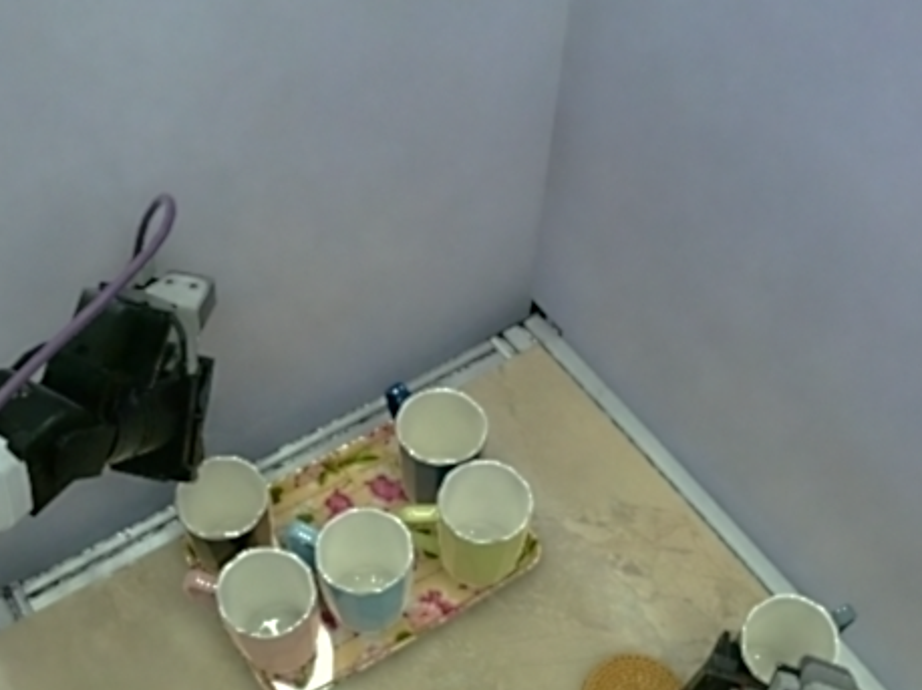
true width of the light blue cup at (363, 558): 3.5 inches.
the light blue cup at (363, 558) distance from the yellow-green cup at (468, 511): 4.3 inches.
